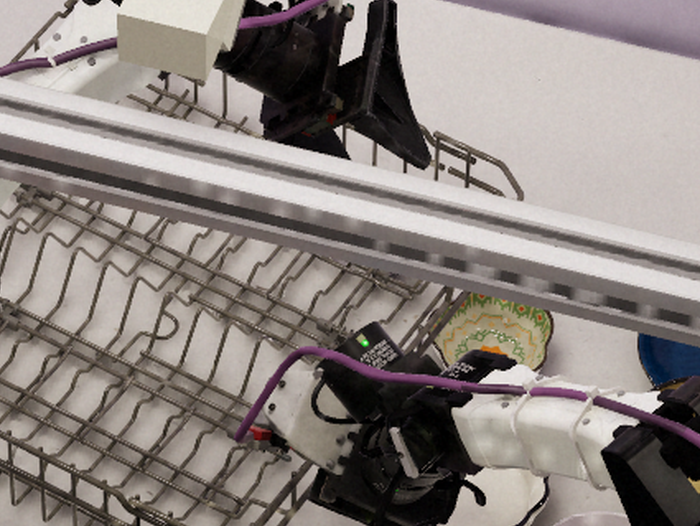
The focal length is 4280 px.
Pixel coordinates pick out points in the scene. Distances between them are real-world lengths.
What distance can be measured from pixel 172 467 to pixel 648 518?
63.2 cm

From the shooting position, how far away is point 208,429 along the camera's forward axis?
11.027 ft

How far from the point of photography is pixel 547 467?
2.889m

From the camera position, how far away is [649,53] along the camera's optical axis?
3.631 meters

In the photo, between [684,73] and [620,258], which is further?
[684,73]

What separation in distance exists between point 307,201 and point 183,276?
1.190 metres

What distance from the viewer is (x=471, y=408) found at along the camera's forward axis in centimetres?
291.5

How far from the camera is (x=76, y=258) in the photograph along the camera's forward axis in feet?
11.399

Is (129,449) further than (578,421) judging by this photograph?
Yes

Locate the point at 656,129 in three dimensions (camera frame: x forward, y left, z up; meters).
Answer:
(3.574, -0.256, 0.111)

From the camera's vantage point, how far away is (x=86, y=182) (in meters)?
2.307

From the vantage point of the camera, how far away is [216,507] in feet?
10.814

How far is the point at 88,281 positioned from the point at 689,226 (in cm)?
49.4

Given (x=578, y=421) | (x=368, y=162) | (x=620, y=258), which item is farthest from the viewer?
(x=368, y=162)

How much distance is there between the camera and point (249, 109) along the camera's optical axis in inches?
141.06

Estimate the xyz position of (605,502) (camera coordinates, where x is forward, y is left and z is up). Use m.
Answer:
(3.319, -0.198, -0.185)

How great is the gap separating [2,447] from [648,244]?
1.184 meters
